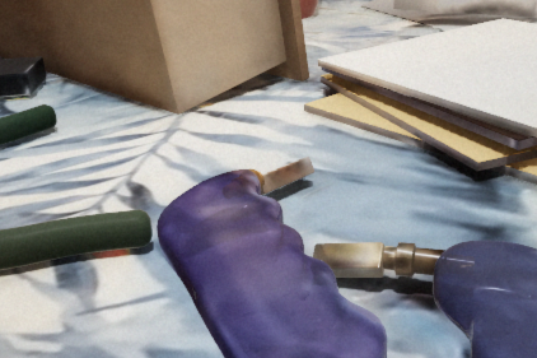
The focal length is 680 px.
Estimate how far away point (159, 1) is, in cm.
34.4
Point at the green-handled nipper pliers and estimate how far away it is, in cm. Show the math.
Location: (43, 235)
Edge pixels: (44, 221), (49, 260)
Size in pixels = √((49 − 44)² + (260 − 221)²) = 39 px
Physical size ≈ 1.3 cm
Distance from the camera = focal length × physical size ÷ size in pixels = 680 × 1.3 ÷ 39 = 22.7 cm
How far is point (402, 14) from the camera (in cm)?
57.1
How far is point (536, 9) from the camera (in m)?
0.53
